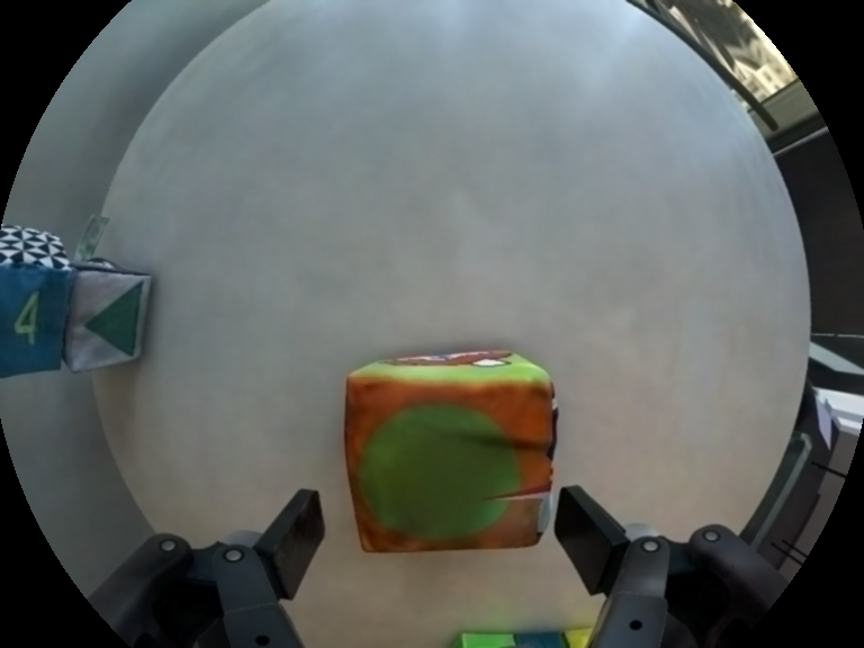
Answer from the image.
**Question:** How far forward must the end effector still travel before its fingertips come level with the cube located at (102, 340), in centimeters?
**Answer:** 3.0 centimetres

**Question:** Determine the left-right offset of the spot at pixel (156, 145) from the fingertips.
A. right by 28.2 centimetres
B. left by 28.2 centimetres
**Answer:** B. left by 28.2 centimetres

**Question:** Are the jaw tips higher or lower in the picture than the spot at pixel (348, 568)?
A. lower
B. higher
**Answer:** B. higher

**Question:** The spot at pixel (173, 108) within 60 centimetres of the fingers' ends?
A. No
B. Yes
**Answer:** B. Yes

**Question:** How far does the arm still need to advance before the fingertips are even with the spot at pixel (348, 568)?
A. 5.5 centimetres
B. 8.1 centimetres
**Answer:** B. 8.1 centimetres

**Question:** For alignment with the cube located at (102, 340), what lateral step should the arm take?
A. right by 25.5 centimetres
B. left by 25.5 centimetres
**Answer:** B. left by 25.5 centimetres

